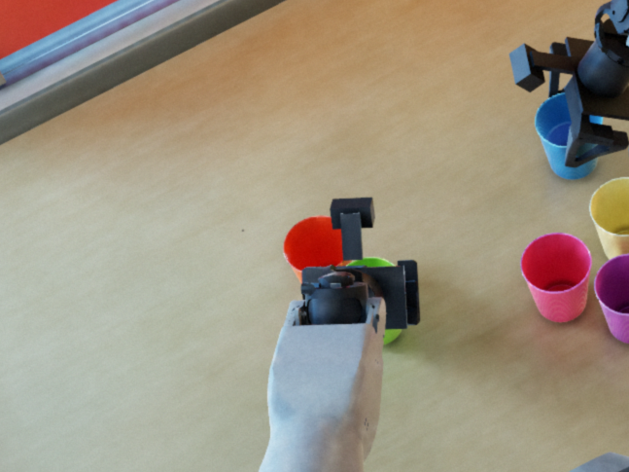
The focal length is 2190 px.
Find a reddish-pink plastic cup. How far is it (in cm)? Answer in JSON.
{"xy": [551, 259], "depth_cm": 238.4}
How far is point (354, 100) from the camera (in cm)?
259.3
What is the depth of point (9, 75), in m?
2.616
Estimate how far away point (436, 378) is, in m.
2.368
